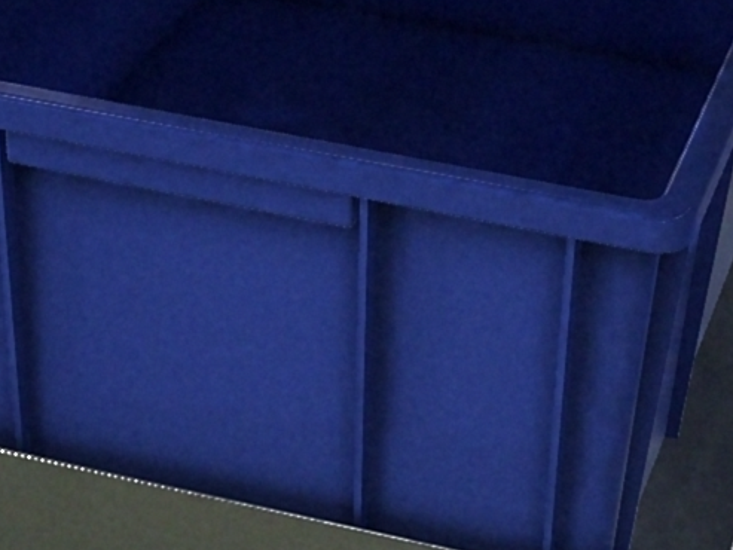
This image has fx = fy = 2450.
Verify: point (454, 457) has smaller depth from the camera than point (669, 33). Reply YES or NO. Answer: YES.
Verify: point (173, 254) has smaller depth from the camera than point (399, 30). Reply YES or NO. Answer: YES.
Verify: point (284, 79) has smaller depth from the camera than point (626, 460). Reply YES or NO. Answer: NO.
